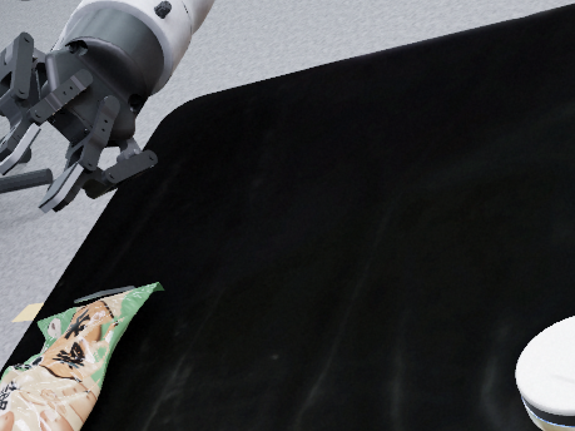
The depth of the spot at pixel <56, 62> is 33 in.
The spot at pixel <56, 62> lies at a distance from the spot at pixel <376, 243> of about 10 in.
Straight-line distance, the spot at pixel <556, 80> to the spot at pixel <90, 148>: 14 in.
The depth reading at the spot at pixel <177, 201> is 40 in.
